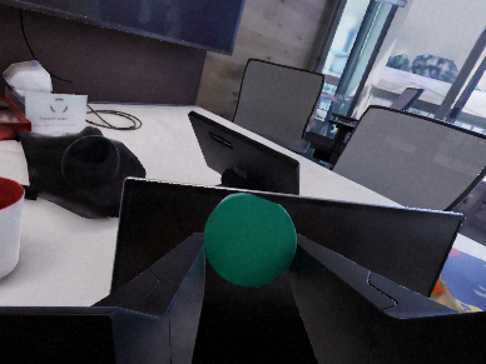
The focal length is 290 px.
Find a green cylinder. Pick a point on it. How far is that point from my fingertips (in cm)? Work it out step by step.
Where the fingertips would meet: at (240, 247), depth: about 10.6 cm
Green cylinder: at (241, 225), depth: about 9.1 cm
Forward = object depth - fingertip depth = 9.1 - 10.6 = -1.5 cm
Right of the fingertips: about -0.1 cm
Down from the fingertips: about -1.1 cm
Distance = sqrt(forward^2 + right^2 + down^2) = sqrt((-1.5)^2 + (-0.1)^2 + (-1.1)^2) = 1.9 cm
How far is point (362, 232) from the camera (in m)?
0.272
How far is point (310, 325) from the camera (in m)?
0.082
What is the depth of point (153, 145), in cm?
88.7
